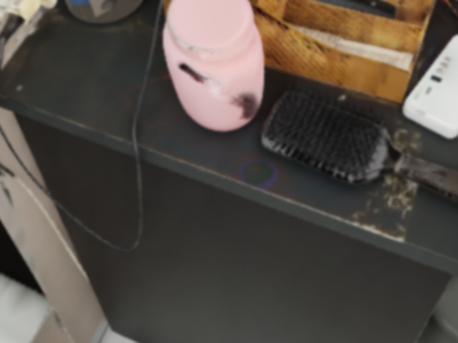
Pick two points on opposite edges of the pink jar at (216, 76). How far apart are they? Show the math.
Real size: about 10.3 cm
Edge pixels: (171, 75), (263, 78)
Size in pixels = sqrt((263 - 171)^2 + (78 - 75)^2) = 92 px
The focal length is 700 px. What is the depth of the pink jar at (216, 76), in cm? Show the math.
Distance = focal length * real size / size in pixels = 700 * 10.3 / 92 = 78.4 cm
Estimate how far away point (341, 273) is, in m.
0.900
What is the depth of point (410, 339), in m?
0.956
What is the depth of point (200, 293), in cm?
120.7
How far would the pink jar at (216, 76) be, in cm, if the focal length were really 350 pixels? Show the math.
Distance = focal length * real size / size in pixels = 350 * 10.3 / 92 = 39.2 cm
